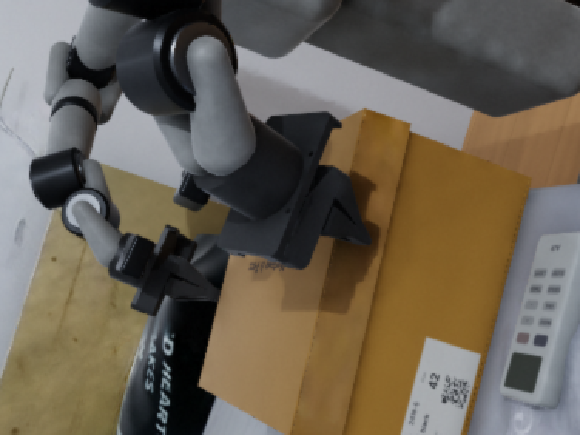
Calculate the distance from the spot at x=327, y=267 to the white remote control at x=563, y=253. ~16.2 centimeters.
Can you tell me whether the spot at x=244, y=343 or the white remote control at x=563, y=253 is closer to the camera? The white remote control at x=563, y=253.
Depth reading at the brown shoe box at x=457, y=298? ~58.6 centimeters.
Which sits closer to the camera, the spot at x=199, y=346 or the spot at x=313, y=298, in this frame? The spot at x=313, y=298.
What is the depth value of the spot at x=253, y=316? ~68.0 centimeters.
